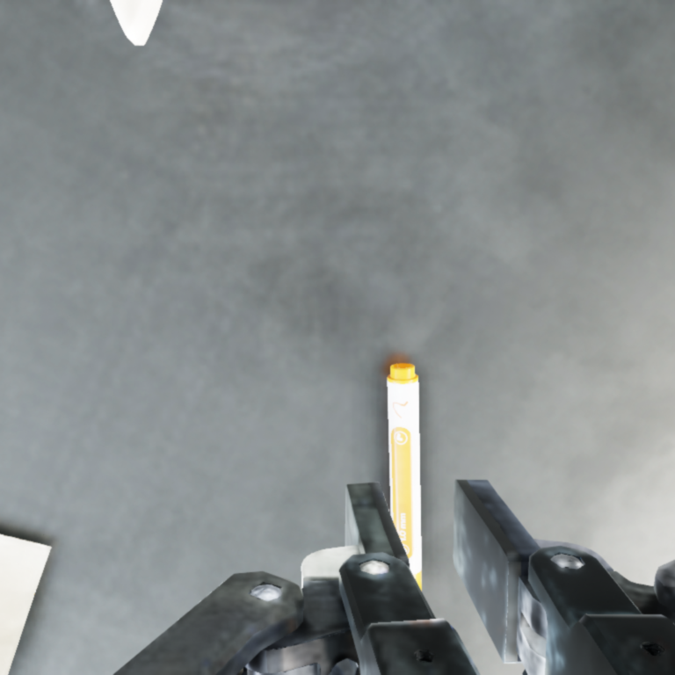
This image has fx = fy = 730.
**Question:** How much up-down offset separates point (x=109, y=184) from the TCP's approach line in the tool frame? Use a full sentence.
**Answer:** In the eye-in-hand camera, the up/down gap between the gripper's aim and point (x=109, y=184) is 76 millimeters up.

**Question:** how far the orange white marker located at (x=407, y=474) from gripper fingers
Use a full sentence.
**Answer:** The separation between the fingertips and the orange white marker located at (x=407, y=474) measures 83 millimeters.

**Question:** Tell me whether the jaws would still fall short of point (x=260, y=387) once pushed 150 millimeters along their axis.
**Answer:** no

**Question:** From the tips of the fingers, how far forward along the approach axis is point (x=109, y=184)? Use a full sentence.
**Answer:** In the gripper's forward direction, the gap from the tips to point (x=109, y=184) measures 91 millimeters.

**Question:** How far is point (x=260, y=387) from the tool's pointing line, up or down, in the wrist camera image? Use a full sentence.
**Answer:** The gripper's vertical error to point (x=260, y=387), expressed in its own frame, is 7 millimeters up.

**Question:** Does reaching point (x=260, y=387) mean moving the hand left or right? Use a full sentence.
**Answer:** Relative to my fingers, point (x=260, y=387) is on my left.

**Question:** Does aligning the hand with point (x=109, y=184) involve moving right?
**Answer:** no

